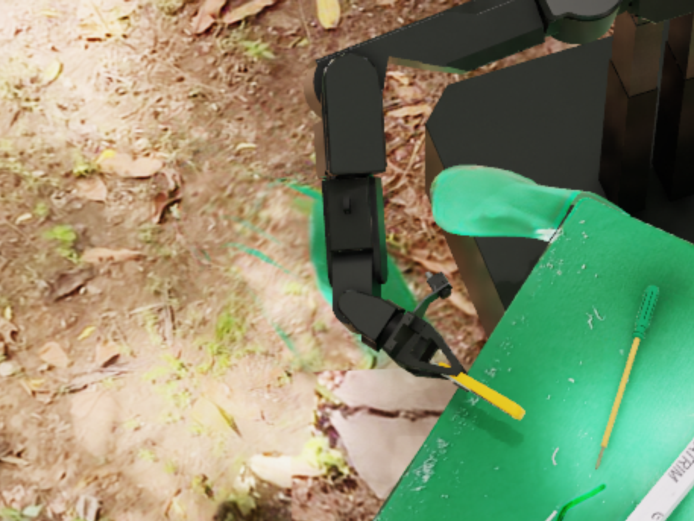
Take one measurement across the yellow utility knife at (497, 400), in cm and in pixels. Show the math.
True size ≈ 10.9 cm
Edge pixels: (454, 376), (523, 415)
Size in the image = sqrt((523 - 454)^2 + (415 - 376)^2) = 79 px
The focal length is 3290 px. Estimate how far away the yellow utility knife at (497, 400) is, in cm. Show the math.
Distance from the camera = focal length * true size / size in the image = 3290 * 10.9 / 79 = 453.9 cm
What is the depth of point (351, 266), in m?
4.575
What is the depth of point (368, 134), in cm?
454.0
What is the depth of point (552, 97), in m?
5.498
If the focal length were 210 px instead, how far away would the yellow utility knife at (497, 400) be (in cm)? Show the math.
Distance from the camera = focal length * true size / size in the image = 210 * 10.9 / 79 = 29.0 cm
